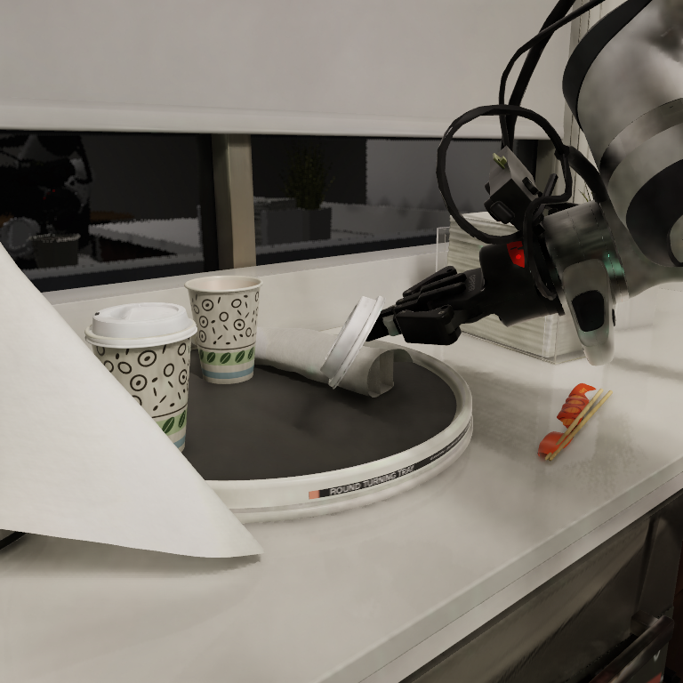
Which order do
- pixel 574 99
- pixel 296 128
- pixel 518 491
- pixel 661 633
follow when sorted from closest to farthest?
pixel 574 99, pixel 518 491, pixel 661 633, pixel 296 128

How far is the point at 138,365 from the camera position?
525 millimetres

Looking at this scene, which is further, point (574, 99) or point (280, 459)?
point (280, 459)

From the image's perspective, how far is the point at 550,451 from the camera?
0.61 m

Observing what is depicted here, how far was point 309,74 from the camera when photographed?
1.05m

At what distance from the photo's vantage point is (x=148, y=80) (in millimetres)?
891

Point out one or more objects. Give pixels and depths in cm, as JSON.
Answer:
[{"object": "white cup lid", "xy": [346, 341], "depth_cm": 53.7}, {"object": "orange utensil packet", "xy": [566, 416], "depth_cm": 70.3}]

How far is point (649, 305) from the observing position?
1071 mm

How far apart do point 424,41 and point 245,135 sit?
41.0 centimetres

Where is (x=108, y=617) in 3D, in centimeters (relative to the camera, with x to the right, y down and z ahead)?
(-14.4, 17.0, 40.3)

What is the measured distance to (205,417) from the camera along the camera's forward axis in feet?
2.16

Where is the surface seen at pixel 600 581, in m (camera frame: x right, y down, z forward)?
(0.224, 0.208, 0.567)

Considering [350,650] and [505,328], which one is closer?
[350,650]

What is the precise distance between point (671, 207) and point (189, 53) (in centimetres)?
73.0

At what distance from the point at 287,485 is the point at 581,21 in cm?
137.3

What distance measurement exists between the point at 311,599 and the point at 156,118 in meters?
0.72

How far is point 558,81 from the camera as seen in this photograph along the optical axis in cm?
146.2

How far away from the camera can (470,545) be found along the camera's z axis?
475 millimetres
